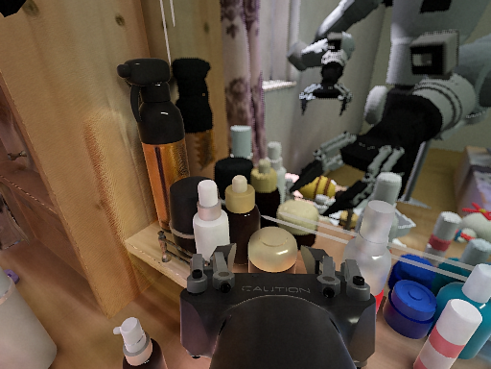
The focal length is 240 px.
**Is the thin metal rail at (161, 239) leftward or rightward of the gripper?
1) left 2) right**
1

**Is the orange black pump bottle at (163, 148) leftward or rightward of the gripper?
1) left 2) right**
1

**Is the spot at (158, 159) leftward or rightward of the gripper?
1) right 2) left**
2

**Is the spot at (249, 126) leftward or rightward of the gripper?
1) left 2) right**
1

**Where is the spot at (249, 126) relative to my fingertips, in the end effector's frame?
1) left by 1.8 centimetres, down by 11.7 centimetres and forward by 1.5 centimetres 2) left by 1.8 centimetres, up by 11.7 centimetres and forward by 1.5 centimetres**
2

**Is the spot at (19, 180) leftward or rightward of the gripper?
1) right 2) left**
2

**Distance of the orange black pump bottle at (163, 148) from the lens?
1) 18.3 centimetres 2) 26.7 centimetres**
2

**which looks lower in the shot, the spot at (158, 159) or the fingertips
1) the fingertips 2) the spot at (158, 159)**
1

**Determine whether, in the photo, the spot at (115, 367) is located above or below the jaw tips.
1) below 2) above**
1

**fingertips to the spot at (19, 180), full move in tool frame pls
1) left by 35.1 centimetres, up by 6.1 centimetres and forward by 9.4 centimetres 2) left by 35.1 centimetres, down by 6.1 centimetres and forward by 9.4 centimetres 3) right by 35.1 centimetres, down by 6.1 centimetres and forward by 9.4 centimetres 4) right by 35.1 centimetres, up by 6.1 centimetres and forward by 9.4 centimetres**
1

